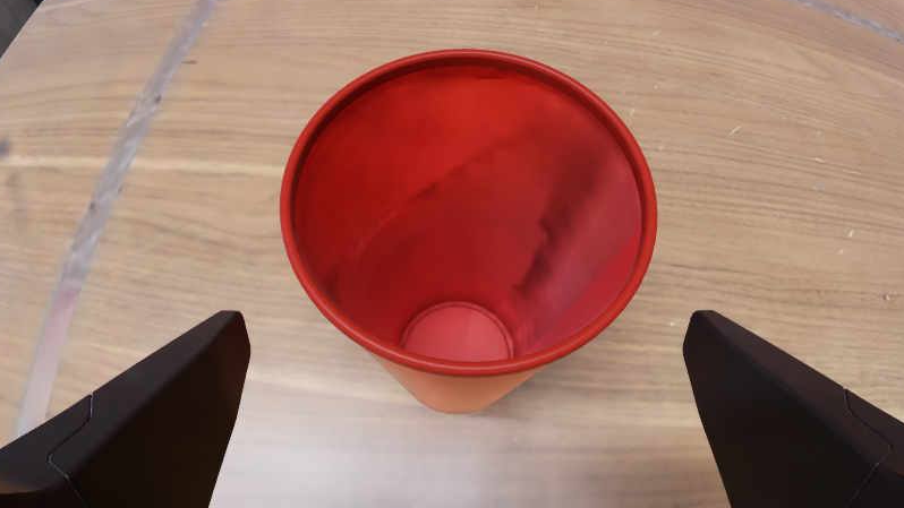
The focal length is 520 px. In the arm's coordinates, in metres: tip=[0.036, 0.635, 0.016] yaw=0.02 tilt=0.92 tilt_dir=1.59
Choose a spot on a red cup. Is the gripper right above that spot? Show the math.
Red cup: at (517, 249)
Where the gripper would land: (458, 410)
Offset right in the image ~ 0.020 m
Offset up in the image ~ 0.051 m
Image right, in the arm's axes = (cos(yaw), sin(yaw)) = (cos(0.02), sin(0.02)) = (1.000, 0.020)
Image up, in the arm's axes = (-sin(yaw), cos(yaw)) = (-0.020, 1.000)
Move = offset right * image right + offset up * image up = 0.020 * (1.000, 0.020) + 0.051 * (-0.020, 1.000) = (0.019, 0.051) m
Target = tip + move = (0.036, 0.635) + (0.019, 0.051) = (0.055, 0.686) m
Distance to move = sqrt(0.019**2 + 0.051**2) = 0.054 m
Lined up (within 0.02 m)? 0.054 >= 0.02, so no
